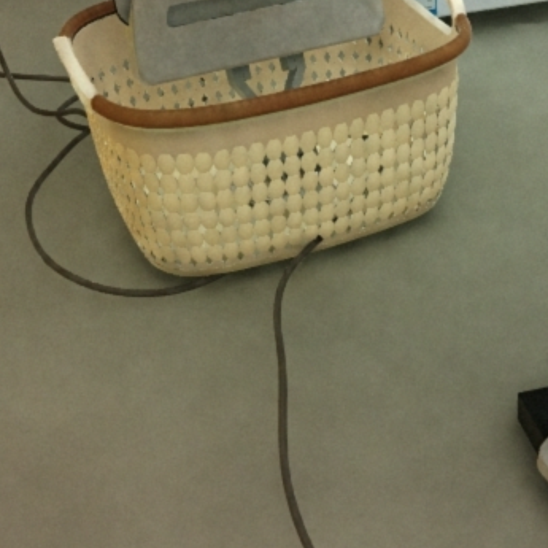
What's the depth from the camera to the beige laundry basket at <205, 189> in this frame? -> approx. 85.4 cm
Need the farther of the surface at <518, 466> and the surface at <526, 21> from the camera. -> the surface at <526, 21>
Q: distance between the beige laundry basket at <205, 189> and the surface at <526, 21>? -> approx. 54.6 cm
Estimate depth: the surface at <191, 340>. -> approx. 86.1 cm
